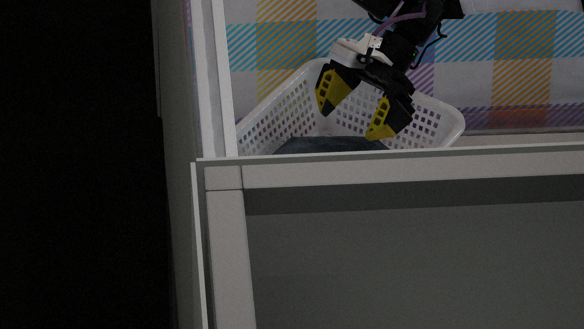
**Question:** Quick one: depth of point (91, 285)?
a) 4.39 metres
b) 8.02 metres
**Answer:** a)

**Question:** At what distance from the camera does point (94, 239) appear?
a) 7.81 metres
b) 1.48 metres
c) 4.49 metres
d) 2.58 metres
**Answer:** c)

**Question:** From the camera, how far is the white plastic basket seen at (281, 92)?
a) 9.44 metres
b) 3.44 metres
c) 5.70 metres
d) 15.65 metres
**Answer:** b)

